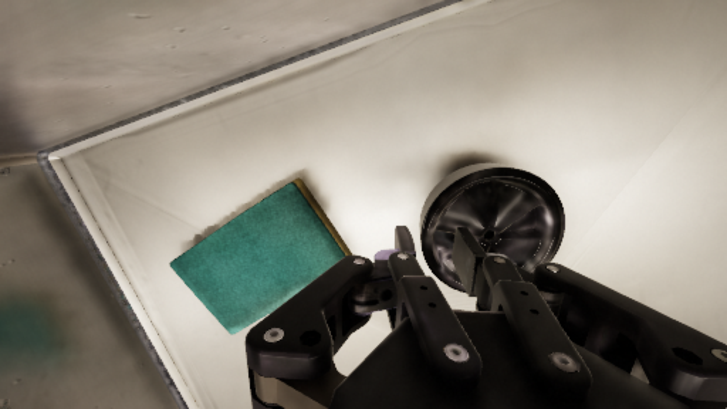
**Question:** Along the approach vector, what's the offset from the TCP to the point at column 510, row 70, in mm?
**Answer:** approx. 45mm

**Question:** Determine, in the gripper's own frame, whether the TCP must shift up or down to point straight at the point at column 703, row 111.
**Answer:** up

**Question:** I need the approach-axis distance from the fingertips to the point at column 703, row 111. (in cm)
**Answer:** approx. 4.0cm

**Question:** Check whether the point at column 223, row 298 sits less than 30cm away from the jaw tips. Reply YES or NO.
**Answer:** YES

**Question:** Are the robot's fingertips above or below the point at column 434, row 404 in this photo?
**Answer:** above

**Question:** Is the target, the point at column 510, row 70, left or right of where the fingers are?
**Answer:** right

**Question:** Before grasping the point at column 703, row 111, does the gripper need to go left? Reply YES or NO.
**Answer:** NO

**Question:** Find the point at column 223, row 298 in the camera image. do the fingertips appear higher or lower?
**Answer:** higher

